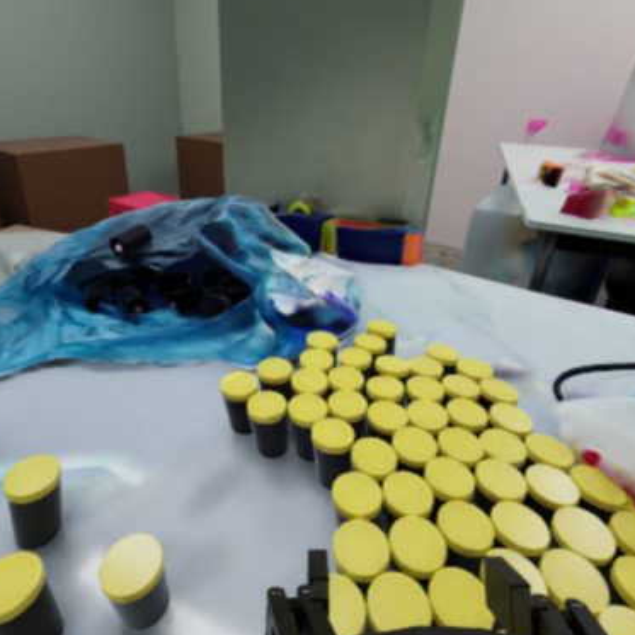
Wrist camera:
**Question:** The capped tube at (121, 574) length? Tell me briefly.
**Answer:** Roughly 5.3 cm at its longest.

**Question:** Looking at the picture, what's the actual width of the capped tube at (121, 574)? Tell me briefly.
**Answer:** The capped tube at (121, 574): about 3.3 cm.

